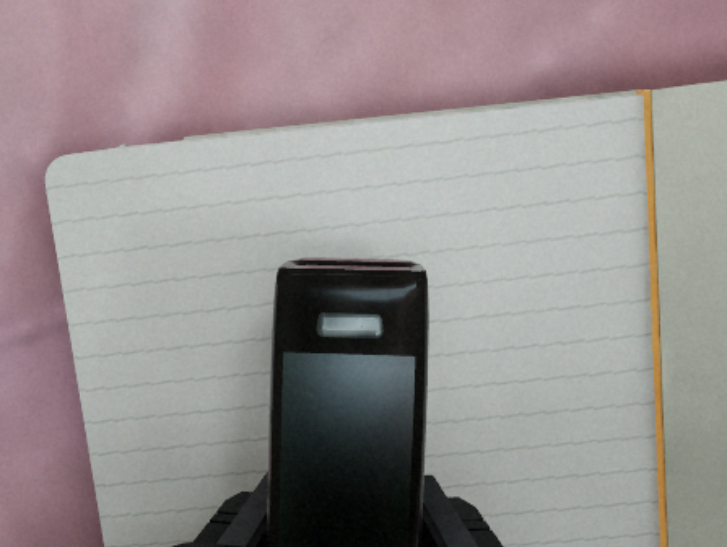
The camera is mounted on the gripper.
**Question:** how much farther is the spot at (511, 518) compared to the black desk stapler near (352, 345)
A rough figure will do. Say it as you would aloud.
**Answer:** Five centimetres.

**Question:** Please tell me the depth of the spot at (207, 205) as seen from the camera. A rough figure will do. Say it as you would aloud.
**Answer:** Sixteen centimetres.

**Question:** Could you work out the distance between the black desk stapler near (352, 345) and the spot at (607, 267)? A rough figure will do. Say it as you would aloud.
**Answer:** Eight centimetres.

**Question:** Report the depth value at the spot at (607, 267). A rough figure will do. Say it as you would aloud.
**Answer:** Seventeen centimetres.

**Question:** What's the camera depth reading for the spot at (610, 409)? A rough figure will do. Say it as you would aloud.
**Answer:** Seventeen centimetres.

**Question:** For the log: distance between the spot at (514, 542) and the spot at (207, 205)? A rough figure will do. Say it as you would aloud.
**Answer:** Eleven centimetres.

